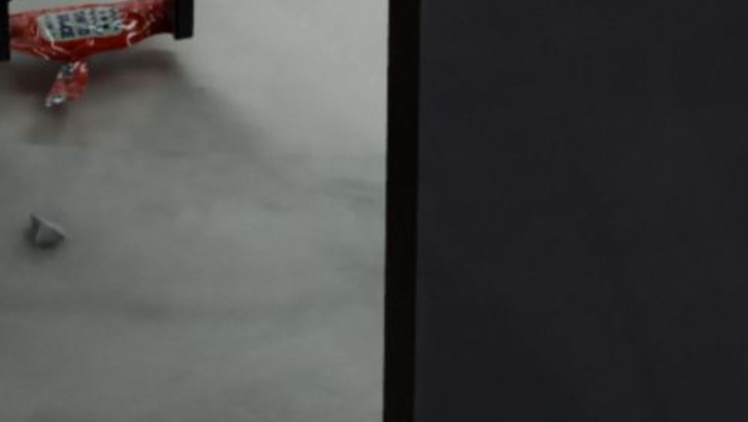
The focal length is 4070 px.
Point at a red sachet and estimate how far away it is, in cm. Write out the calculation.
Pixel: (80, 37)
Opposite edges: (43, 57), (172, 29)
Size in pixels = sqrt((172 - 43)**2 + (57 - 29)**2) = 132 px
Actual size ~ 5.2 cm
Distance from the camera = focal length * actual size / size in pixels = 4070 * 5.2 / 132 = 160.3 cm
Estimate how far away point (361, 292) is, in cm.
141.8
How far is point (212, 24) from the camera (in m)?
1.579
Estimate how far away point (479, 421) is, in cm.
90.0
